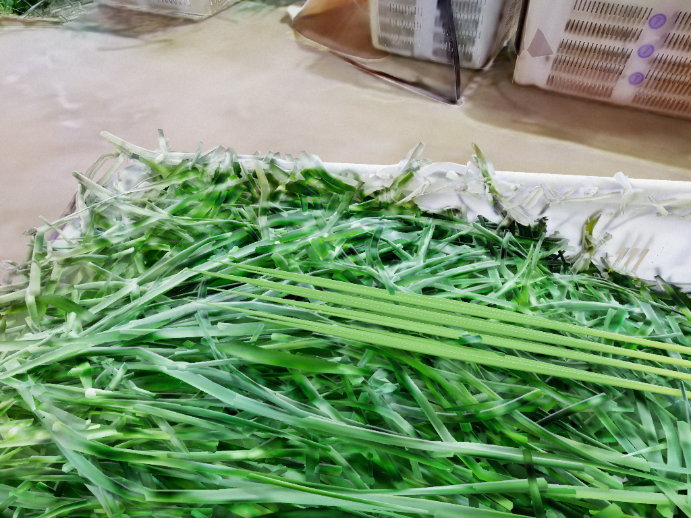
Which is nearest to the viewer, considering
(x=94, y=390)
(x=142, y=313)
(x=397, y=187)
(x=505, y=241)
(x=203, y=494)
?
(x=203, y=494)

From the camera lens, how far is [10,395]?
0.802ft

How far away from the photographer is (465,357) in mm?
263

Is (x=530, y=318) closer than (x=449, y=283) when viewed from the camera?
Yes

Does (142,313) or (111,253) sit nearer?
(142,313)

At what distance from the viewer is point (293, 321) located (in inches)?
10.41

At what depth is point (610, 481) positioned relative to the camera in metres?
0.223

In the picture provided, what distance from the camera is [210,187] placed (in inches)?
15.59

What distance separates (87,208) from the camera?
343 mm

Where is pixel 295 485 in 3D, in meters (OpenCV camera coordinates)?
(-0.024, 0.112, 0.206)

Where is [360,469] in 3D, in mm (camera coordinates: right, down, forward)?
(8, 119, 237)

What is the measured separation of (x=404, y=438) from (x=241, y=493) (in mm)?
89

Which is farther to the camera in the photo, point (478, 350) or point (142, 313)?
point (142, 313)

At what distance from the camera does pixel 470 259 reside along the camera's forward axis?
14.64 inches

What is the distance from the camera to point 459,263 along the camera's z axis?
37.2cm

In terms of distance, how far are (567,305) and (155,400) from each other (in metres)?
0.299

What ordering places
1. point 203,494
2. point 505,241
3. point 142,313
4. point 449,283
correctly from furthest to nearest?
point 505,241, point 449,283, point 142,313, point 203,494

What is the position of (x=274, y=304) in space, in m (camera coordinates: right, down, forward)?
(-0.051, 0.033, 0.304)

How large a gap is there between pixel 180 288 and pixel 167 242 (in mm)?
61

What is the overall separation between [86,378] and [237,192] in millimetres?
211

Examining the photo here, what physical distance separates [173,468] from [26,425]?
0.086 m

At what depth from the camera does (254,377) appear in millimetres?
261

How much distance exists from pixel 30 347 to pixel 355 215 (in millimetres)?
260
